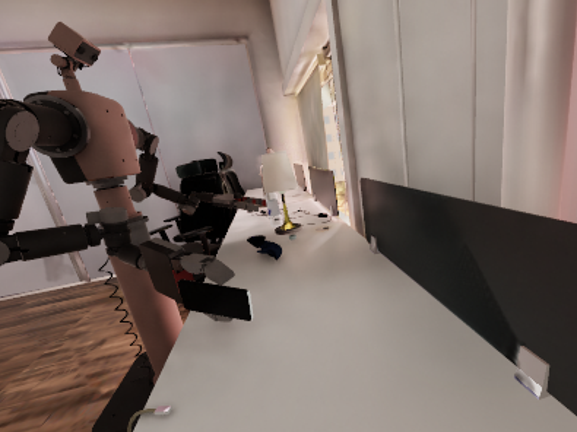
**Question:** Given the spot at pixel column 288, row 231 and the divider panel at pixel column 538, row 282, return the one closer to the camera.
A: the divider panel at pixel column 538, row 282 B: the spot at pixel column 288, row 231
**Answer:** A

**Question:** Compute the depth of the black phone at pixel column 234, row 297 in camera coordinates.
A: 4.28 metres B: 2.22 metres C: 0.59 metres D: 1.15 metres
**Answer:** C

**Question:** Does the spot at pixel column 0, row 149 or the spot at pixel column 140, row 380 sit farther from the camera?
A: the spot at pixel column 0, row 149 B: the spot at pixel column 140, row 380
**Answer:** B

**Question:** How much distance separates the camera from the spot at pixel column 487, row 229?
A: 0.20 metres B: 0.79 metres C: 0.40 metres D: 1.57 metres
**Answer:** C

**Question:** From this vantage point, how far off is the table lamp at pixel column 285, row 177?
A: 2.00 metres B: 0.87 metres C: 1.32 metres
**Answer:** C

